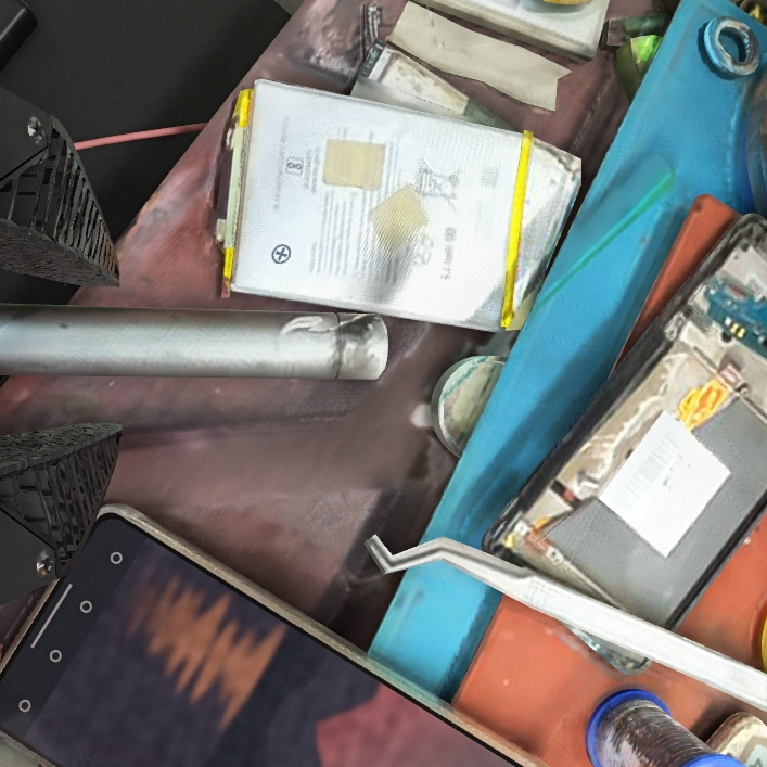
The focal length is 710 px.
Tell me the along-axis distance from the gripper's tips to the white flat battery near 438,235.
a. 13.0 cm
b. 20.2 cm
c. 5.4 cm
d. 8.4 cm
c.
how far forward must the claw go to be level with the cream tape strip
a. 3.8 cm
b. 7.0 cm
b.
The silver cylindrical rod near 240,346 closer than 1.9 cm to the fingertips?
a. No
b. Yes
a.
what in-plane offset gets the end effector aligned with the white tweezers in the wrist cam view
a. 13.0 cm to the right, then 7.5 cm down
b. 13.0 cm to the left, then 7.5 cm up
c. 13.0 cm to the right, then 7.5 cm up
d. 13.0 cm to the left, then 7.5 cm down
a.
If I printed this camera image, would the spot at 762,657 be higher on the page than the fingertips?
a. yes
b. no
b.
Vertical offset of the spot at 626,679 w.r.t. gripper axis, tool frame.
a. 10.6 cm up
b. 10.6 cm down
b.
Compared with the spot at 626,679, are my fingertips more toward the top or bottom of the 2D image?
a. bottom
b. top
b.
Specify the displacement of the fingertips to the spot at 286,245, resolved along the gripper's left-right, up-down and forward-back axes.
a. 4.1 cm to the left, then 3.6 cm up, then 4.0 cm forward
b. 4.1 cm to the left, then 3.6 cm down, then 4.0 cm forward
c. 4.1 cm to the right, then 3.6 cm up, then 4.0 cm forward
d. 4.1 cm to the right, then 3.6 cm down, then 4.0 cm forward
c.
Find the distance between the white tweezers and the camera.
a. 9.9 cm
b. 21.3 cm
b.
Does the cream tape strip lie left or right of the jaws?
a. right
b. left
a.
